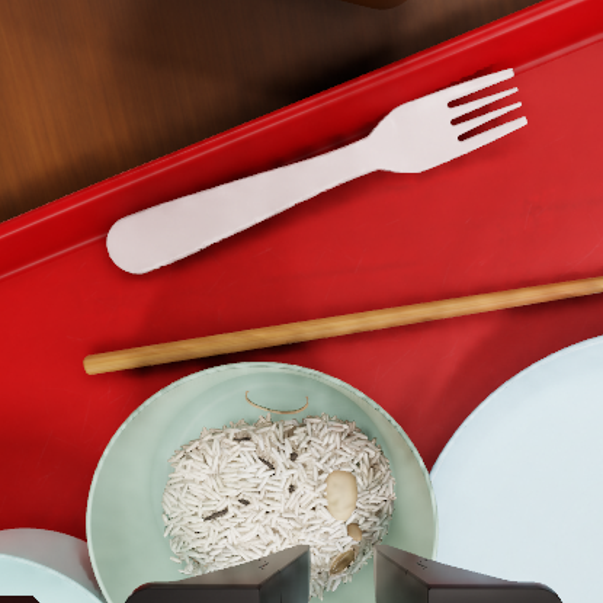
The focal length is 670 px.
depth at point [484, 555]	0.262m
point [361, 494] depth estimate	0.257m
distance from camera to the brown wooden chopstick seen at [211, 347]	0.256m
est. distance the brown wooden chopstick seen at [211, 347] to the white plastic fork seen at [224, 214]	0.050m
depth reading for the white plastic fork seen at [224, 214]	0.251m
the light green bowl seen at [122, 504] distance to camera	0.242m
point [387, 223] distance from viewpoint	0.256m
